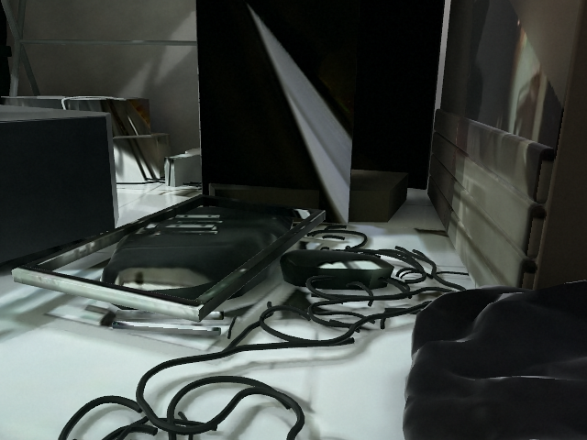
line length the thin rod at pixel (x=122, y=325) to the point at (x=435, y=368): 38.1 cm
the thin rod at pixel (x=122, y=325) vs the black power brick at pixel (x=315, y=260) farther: the black power brick
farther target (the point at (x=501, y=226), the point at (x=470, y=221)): the point at (x=470, y=221)
